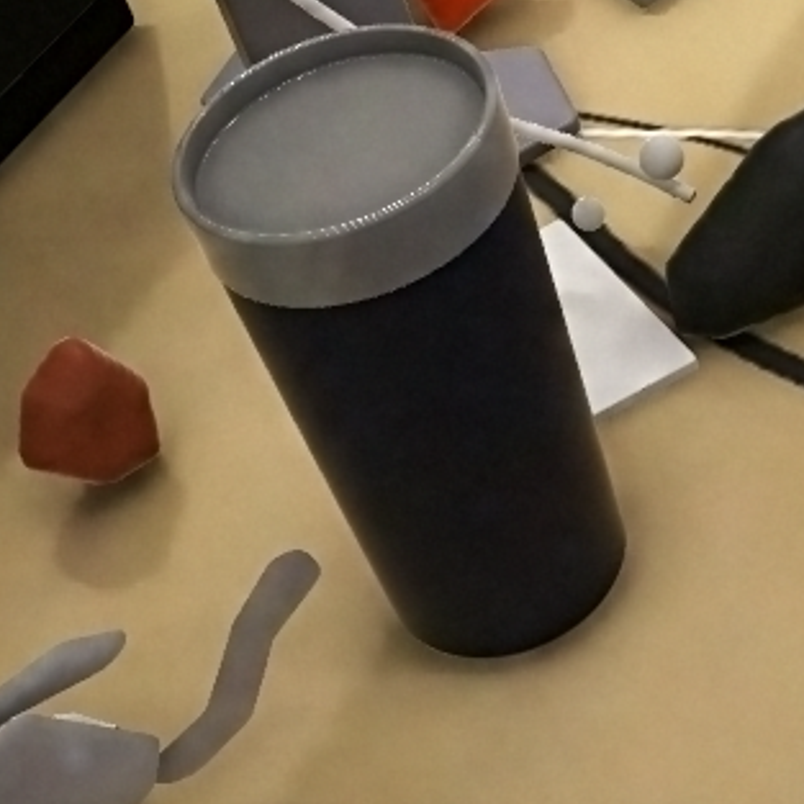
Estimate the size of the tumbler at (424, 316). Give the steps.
True span ≈ 19.1 cm
Edge pixels: (289, 46), (578, 623)
Apparent span = √((578 - 289)² + (623 - 46)²) = 645 px
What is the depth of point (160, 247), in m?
0.906
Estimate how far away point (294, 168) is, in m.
0.627
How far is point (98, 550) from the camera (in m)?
0.788
